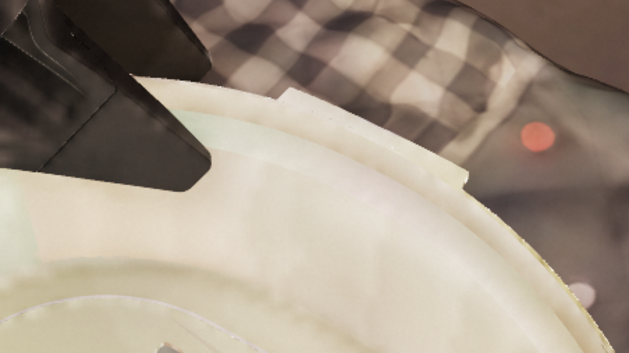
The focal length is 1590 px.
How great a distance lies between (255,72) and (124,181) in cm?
8.7

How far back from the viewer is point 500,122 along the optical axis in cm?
42.6

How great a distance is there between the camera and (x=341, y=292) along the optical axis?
381mm

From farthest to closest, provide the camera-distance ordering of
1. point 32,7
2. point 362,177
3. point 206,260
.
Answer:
point 206,260
point 362,177
point 32,7

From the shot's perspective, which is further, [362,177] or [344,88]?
[344,88]

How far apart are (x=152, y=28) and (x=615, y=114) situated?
12.6 cm

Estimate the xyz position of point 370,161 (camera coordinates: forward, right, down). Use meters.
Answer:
(0.364, 0.013, -0.003)

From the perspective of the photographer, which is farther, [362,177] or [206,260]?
[206,260]

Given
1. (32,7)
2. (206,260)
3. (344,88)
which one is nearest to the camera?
(32,7)

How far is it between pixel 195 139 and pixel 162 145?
0.033ft

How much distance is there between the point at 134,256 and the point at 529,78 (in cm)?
12.0

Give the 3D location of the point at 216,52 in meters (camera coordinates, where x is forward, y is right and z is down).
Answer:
(0.436, -0.027, -0.034)

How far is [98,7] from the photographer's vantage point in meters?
0.386

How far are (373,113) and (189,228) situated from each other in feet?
0.223

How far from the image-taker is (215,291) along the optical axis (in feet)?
1.285

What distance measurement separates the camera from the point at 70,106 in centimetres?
33.6

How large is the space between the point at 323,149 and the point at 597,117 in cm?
9.3

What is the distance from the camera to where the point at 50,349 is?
1.246 feet

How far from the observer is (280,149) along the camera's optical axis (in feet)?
1.208

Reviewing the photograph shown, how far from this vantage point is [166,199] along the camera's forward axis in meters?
0.384

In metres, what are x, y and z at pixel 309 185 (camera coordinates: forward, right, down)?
(0.369, -0.001, 0.002)

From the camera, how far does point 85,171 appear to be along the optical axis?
1.143ft
